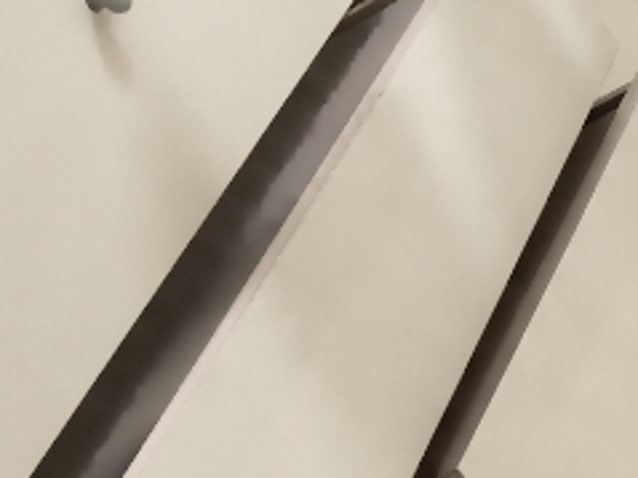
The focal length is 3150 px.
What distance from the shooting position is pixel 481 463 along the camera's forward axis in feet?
4.638

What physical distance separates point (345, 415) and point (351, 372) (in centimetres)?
2.6

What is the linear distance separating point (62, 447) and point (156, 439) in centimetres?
16.7

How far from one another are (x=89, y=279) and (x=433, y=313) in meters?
0.172

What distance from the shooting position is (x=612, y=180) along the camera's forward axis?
1.635 meters

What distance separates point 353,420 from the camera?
1.388 metres

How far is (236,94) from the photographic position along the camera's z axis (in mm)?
1594

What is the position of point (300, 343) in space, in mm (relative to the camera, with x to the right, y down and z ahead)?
(-8, 45, 1380)

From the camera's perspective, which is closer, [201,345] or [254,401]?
[254,401]

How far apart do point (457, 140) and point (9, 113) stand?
0.263m

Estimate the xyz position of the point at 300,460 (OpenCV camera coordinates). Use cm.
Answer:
(-0.8, 9.4, 134.0)

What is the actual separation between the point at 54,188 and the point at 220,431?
0.182m

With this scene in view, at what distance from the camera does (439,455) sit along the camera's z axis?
1.487 meters

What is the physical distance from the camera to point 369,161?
1.501m

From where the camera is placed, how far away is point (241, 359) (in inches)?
52.63

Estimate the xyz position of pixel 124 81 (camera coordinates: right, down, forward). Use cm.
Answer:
(-9.3, -7.5, 151.5)

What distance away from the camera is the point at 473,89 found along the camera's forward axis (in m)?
1.623

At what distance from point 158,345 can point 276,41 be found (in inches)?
9.30

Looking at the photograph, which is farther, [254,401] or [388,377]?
[388,377]

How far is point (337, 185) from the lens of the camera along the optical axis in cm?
146.6
